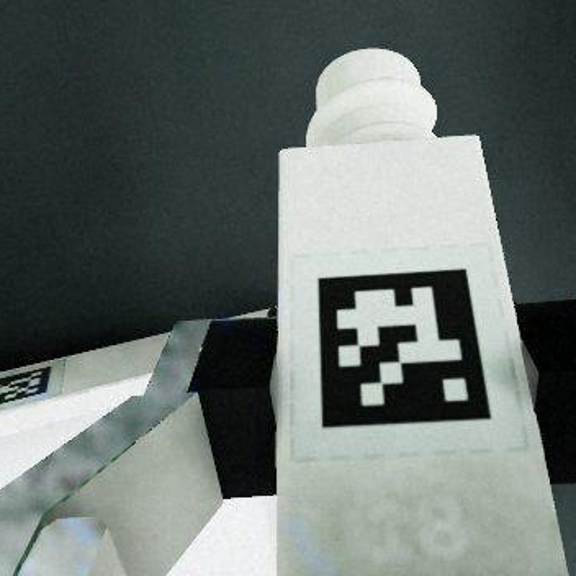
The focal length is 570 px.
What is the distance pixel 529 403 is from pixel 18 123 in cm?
14.8

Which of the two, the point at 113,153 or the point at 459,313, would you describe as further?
the point at 113,153

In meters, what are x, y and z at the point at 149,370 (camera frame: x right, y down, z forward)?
(-0.035, 0.021, 0.153)

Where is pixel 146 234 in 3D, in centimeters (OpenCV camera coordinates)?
(-4.2, -1.6, 17.4)

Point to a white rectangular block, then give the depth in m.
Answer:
[387, 442], 0.065 m

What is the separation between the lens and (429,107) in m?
0.098

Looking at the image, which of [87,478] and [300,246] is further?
[300,246]

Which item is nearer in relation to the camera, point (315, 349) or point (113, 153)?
point (315, 349)

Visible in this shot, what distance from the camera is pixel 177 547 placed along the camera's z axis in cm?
6.8

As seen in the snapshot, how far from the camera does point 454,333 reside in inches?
2.72

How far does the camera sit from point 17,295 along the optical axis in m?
0.167

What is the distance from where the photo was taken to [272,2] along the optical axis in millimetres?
170

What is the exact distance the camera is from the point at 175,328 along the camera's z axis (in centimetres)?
7.8

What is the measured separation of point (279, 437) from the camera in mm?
67

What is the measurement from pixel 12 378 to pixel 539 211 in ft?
0.623

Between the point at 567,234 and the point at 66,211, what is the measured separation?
7.30 inches

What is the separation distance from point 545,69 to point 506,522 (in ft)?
0.640

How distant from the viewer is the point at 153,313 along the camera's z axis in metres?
0.180
